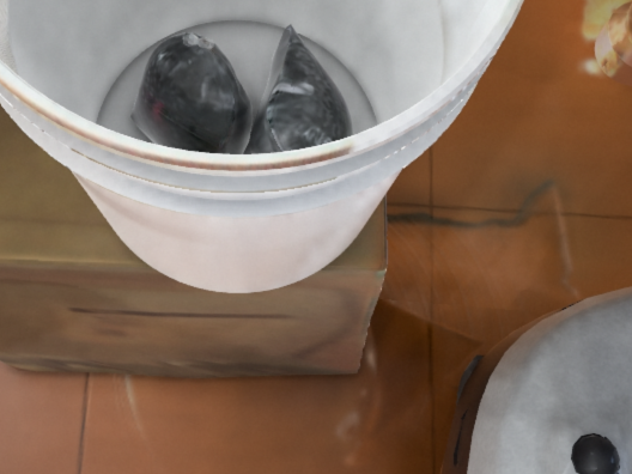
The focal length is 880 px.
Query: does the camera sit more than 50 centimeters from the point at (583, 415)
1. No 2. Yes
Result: 2.
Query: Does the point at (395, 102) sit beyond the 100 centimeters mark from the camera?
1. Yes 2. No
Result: 2.
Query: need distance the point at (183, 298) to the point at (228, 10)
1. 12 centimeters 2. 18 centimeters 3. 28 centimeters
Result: 3.
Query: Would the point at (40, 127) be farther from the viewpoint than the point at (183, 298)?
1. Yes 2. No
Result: 2.
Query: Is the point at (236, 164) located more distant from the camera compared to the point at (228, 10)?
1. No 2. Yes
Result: 1.
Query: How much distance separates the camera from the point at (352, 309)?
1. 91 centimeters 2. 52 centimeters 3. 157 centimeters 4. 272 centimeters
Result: 1.
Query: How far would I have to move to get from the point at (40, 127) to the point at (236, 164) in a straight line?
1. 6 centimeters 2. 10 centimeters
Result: 2.
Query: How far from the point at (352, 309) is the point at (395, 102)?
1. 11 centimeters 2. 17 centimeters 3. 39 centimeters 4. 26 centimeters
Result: 4.
